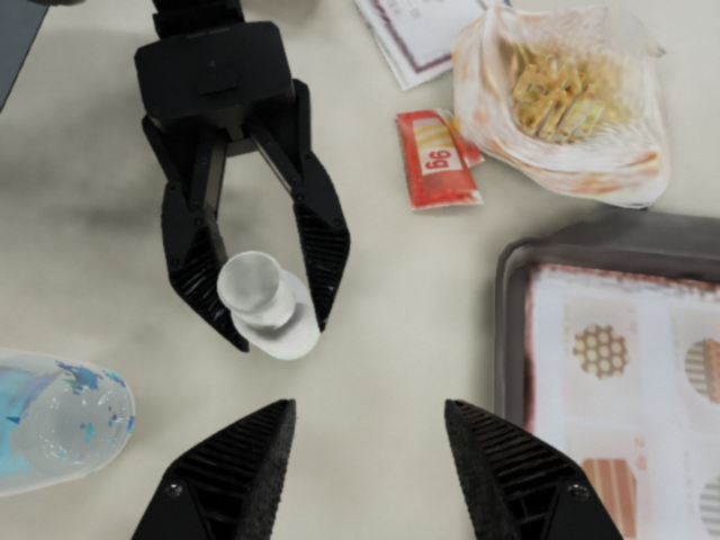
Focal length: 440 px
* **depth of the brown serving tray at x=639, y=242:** 29 centimetres
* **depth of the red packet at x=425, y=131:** 33 centimetres
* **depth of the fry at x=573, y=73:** 31 centimetres
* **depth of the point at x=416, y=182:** 32 centimetres
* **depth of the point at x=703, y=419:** 27 centimetres
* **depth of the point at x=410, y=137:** 33 centimetres
